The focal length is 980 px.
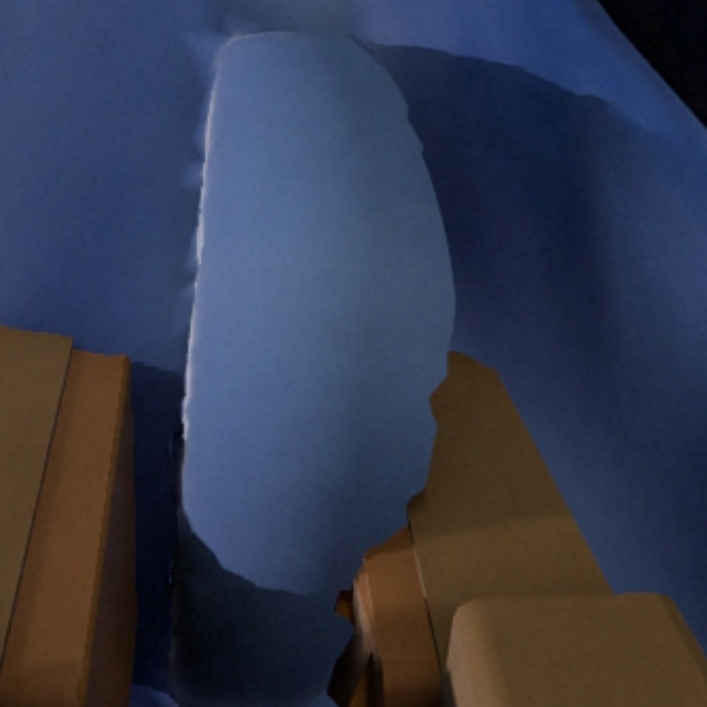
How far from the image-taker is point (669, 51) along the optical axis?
0.108m

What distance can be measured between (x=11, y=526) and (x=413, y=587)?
0.016 m

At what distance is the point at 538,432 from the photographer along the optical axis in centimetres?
5.0

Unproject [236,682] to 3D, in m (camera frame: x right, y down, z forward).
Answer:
(-0.005, 0.014, 0.045)

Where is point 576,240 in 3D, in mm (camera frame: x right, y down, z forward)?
(11, -5, 48)

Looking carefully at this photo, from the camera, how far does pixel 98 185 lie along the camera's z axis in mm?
51

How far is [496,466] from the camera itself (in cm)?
4.4

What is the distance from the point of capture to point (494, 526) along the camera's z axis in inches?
1.61

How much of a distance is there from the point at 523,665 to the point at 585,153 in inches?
1.02

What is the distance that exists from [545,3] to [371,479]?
2.6 cm

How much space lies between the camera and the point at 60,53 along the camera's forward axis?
0.170ft

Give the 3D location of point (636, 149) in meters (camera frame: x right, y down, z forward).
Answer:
(0.013, -0.010, 0.046)

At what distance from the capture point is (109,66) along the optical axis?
52 millimetres

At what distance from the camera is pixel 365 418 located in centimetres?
3.7

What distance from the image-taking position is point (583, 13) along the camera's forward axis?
48 mm
